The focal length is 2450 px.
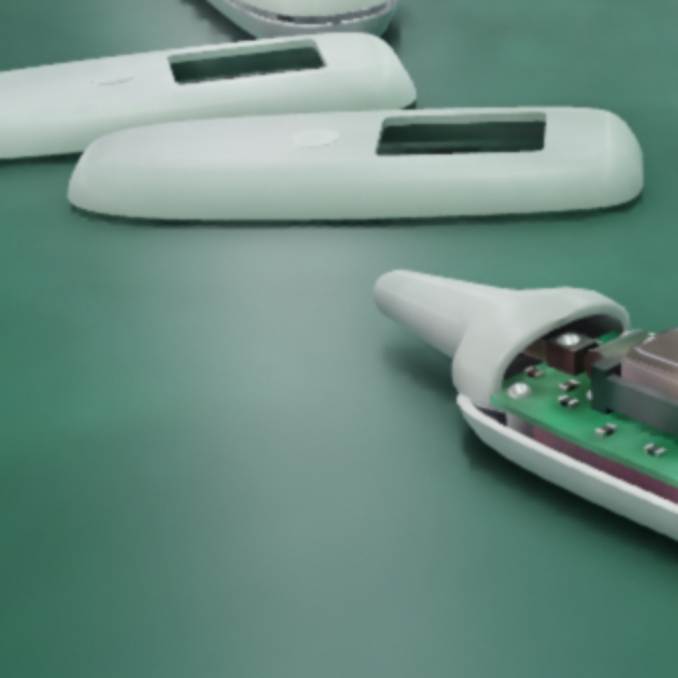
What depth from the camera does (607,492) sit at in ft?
0.943

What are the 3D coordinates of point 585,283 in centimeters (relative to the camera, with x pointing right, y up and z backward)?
(3.6, 0.8, -35.9)

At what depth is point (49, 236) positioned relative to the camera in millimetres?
392

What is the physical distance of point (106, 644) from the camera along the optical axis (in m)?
0.277

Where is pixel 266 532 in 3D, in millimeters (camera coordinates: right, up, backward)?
(-9, -24, -297)

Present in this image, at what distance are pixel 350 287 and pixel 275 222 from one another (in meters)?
0.030

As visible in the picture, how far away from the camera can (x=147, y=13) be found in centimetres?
49.9

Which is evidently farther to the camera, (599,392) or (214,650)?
(599,392)

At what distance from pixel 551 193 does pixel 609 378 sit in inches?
3.55

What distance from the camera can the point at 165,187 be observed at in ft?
1.283

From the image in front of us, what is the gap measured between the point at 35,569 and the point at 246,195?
0.109m

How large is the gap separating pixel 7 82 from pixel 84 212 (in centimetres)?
4.9

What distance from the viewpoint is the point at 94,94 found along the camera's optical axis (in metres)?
0.428

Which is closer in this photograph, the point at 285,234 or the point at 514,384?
the point at 514,384

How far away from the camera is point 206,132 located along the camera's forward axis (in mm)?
406

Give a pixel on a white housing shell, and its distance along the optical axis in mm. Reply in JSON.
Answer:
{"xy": [319, 153], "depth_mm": 393}

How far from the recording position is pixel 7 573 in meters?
0.293
